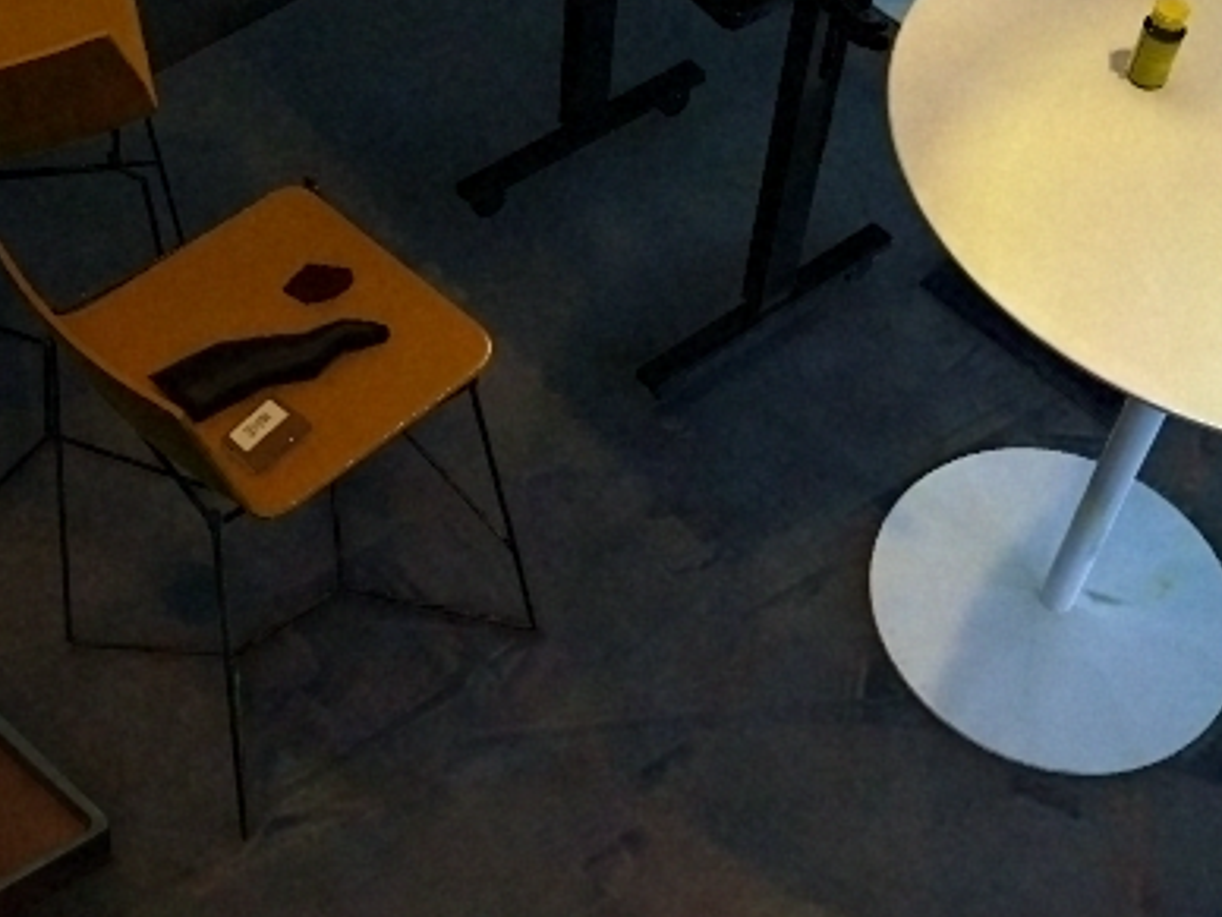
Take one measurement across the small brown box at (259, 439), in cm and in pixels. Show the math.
True size ~ 9.4 cm
Edge pixels: (237, 459), (294, 409)
Size in pixels = sqrt((294 - 237)**2 + (459 - 409)**2) = 76 px
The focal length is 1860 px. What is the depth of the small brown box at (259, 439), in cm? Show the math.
Depth = focal length * true size / size in pixels = 1860 * 9.4 / 76 = 230.1 cm
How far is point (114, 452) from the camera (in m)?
3.057
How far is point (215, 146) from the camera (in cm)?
350.4
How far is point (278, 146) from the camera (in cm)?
351.4
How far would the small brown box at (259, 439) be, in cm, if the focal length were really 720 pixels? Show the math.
Depth = focal length * true size / size in pixels = 720 * 9.4 / 76 = 89.1 cm
